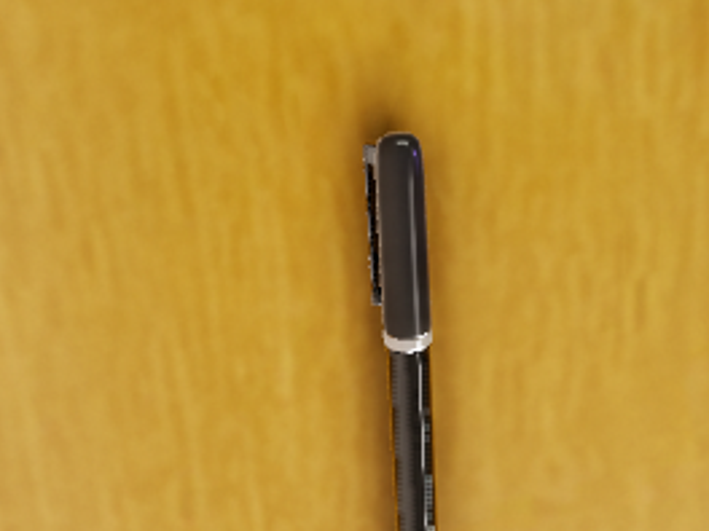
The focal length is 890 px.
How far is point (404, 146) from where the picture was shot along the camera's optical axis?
0.19 metres

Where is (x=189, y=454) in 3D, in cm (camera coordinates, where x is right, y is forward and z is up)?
(-4.3, 23.9, -4.9)

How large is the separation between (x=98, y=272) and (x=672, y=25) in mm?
146

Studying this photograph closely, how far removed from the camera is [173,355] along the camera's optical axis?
22.7 cm

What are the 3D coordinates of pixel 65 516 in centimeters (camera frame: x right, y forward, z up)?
(-7.7, 24.6, -6.7)

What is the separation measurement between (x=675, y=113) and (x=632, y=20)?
0.03m

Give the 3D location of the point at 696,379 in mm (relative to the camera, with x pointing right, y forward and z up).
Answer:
(88, 232, -29)

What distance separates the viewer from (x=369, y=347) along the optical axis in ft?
0.74

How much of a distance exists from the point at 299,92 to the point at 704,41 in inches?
3.62

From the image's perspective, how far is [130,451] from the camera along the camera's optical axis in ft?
0.78

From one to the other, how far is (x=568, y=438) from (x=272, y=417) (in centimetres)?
7.7

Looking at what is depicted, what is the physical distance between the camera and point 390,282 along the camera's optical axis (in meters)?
0.21

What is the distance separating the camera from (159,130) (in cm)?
20.3

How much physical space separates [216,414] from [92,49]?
97mm

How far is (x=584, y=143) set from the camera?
206mm

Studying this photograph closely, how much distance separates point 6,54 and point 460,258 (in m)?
0.12

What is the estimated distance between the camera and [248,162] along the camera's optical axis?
0.21 m

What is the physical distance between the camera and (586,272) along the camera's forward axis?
22.0cm
